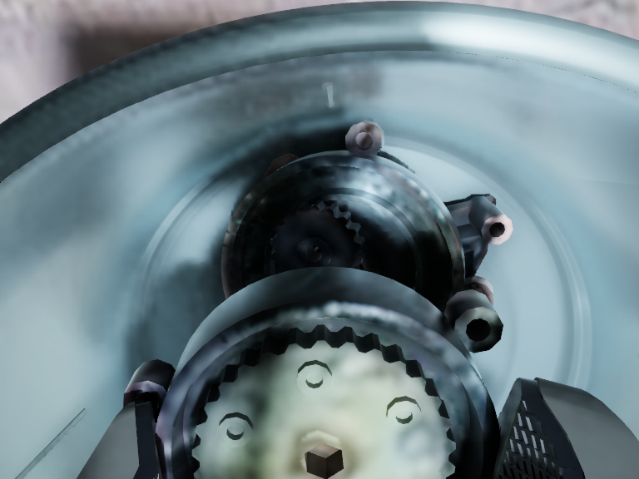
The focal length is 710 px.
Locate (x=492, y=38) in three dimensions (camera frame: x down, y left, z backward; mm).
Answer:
(-23, -20, -83)

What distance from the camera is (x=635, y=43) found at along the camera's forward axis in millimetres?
83

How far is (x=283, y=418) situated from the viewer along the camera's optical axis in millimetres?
114

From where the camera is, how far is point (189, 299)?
0.195m

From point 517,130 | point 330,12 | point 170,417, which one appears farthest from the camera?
point 517,130

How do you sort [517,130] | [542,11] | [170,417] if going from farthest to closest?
[542,11], [517,130], [170,417]

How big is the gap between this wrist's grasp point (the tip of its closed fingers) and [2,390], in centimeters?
6.8

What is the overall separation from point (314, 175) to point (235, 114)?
37mm

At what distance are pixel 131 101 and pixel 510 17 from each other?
0.045 m

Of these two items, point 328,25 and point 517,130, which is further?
point 517,130

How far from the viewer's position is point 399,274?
6.73 inches

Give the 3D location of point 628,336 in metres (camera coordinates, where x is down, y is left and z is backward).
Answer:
(0.024, -0.077, -0.178)

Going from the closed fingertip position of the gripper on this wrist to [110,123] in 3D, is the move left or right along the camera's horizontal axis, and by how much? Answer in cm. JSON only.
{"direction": "left", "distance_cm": 2.7}

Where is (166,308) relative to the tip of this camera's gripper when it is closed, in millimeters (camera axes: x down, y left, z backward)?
(-10, 43, -68)

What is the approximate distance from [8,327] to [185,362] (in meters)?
0.049

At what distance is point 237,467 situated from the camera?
117 mm

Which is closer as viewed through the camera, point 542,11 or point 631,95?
point 631,95

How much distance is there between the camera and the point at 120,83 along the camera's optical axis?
0.276 ft

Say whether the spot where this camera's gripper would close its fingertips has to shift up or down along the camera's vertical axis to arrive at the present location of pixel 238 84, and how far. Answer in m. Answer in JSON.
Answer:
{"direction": "up", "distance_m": 0.049}

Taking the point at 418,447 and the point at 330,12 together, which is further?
the point at 418,447

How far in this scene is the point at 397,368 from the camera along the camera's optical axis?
11.2 cm

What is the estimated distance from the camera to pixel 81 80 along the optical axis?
0.278ft

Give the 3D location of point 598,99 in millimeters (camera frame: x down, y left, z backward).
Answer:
(-18, -36, -93)

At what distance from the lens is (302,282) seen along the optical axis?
0.114 metres

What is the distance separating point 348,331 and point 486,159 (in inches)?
3.29

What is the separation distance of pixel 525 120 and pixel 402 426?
62mm

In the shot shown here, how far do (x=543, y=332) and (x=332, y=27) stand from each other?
0.140 metres
